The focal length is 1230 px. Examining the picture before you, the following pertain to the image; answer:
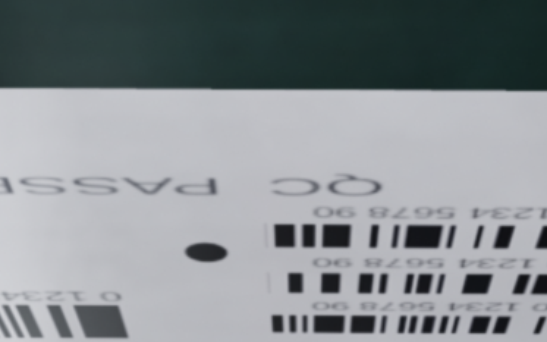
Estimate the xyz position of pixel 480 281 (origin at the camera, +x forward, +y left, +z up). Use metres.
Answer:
(0.083, -0.014, -0.007)

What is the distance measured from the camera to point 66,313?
89 mm

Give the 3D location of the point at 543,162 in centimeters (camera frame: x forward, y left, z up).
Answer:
(7.0, -1.5, 0.0)

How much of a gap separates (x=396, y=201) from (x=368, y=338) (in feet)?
0.070

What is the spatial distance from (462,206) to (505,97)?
0.039 ft

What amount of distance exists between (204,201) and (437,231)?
0.049ft

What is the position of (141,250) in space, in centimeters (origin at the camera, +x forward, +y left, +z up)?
(8.0, 0.9, -0.5)

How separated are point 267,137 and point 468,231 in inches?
0.65

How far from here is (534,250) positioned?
0.260 feet

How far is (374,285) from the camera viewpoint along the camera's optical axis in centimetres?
8.4

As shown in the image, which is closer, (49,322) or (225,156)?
(225,156)

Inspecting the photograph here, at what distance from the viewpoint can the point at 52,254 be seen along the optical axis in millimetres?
81

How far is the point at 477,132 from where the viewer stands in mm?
67

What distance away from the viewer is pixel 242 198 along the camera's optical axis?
0.074 m

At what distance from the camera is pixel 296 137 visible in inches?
2.67

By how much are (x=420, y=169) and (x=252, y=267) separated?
0.054ft

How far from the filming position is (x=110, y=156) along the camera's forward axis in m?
0.070

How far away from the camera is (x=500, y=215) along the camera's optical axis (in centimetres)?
7.5

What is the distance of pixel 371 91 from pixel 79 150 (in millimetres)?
17
